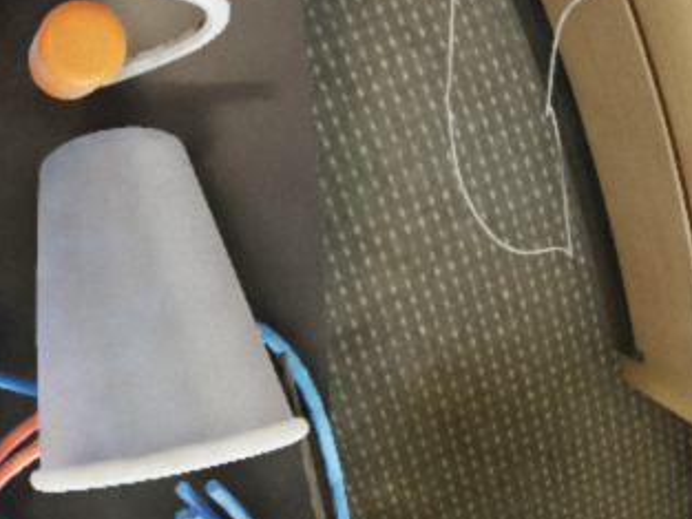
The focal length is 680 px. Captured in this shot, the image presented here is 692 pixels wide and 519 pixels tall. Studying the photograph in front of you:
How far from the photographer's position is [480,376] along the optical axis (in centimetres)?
107.2

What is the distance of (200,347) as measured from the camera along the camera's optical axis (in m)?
0.177

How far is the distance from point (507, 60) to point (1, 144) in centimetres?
89.2

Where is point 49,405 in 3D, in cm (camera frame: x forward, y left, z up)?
(17.3, 8.1, -4.2)

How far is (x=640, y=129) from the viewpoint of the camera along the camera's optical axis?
79.8 cm

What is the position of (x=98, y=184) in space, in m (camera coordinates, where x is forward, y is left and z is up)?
(0.186, 0.072, 0.022)

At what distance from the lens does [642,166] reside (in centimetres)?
82.7

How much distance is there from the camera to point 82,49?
0.464 ft

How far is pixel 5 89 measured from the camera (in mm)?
226

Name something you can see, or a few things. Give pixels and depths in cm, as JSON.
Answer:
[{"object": "plastic cup", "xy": [177, 356], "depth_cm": 17.2}]

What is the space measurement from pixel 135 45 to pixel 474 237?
33.17 inches

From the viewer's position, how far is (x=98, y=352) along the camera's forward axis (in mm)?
170

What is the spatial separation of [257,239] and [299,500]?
11.4cm

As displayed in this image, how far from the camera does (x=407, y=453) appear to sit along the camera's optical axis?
1070 mm

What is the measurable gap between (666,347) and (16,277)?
918mm
